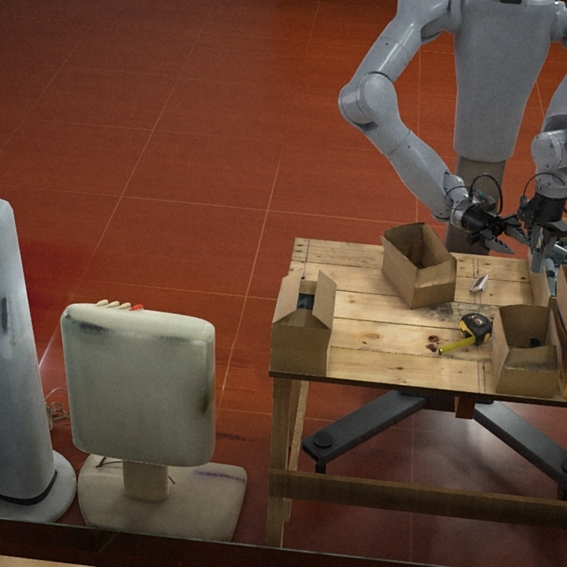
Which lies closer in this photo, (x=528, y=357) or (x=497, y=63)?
(x=528, y=357)

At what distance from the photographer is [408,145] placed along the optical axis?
2.397 meters

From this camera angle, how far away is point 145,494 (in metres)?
2.758

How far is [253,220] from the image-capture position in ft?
13.256

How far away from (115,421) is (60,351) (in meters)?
0.833

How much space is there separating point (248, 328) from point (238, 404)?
0.379 metres

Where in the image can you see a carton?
(298,365)

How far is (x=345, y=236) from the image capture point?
13.033ft

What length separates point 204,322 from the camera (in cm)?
243.9

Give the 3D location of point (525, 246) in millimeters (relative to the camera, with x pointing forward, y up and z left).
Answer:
(3966, 139, -918)

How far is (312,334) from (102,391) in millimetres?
610

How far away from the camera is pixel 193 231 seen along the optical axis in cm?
395.7

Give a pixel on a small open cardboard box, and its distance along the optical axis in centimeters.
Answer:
[413,252], 261.9 centimeters

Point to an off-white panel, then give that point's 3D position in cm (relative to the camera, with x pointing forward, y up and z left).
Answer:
(129, 420), at (256.1, -33.6, 37.8)

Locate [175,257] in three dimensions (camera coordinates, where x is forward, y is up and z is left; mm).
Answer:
(3809, 96, 394)

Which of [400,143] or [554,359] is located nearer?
[554,359]

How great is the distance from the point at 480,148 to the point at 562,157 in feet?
1.778

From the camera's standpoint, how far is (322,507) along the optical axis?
2.842m

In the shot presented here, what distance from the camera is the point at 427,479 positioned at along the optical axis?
9.662 feet

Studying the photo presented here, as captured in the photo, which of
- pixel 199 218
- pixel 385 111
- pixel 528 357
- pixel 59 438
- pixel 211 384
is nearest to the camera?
pixel 528 357
